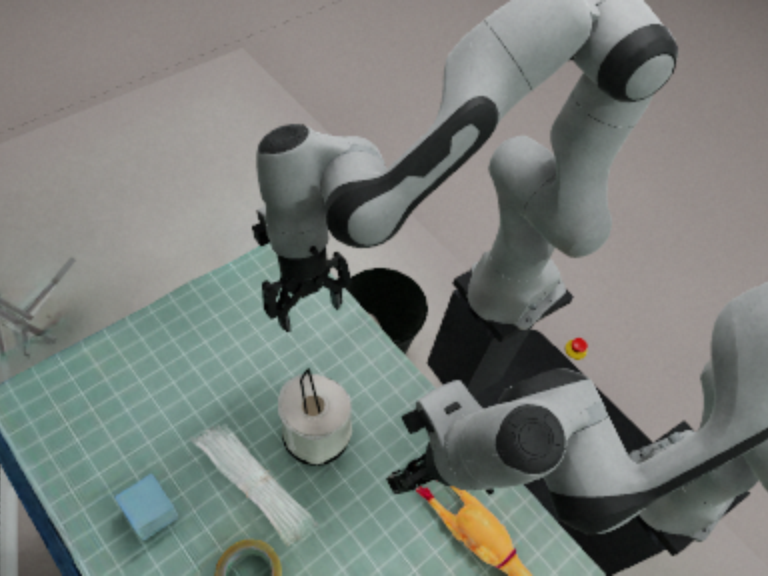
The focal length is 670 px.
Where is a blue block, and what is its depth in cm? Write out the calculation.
Position in the image: (145, 507)
Edge pixels: (133, 486), (161, 529)
Size in the image = √((161 − 133)² + (529 − 486)²) = 51 px
Physical size ≈ 9.0 cm
Depth = focal length × physical size ÷ size in the image = 670 × 9.0 ÷ 51 = 118.2 cm
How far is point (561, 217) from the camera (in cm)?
109.4
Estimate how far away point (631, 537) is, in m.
1.27
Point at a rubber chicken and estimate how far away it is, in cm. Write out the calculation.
Position in the image: (475, 531)
Edge pixels: (464, 543), (491, 512)
Size in the image = √((491 − 464)² + (543 − 512)²) = 41 px
Physical size ≈ 7.0 cm
Depth = focal length × physical size ÷ size in the image = 670 × 7.0 ÷ 41 = 114.4 cm
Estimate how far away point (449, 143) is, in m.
0.82
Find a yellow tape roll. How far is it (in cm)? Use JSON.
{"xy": [241, 551], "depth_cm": 108.4}
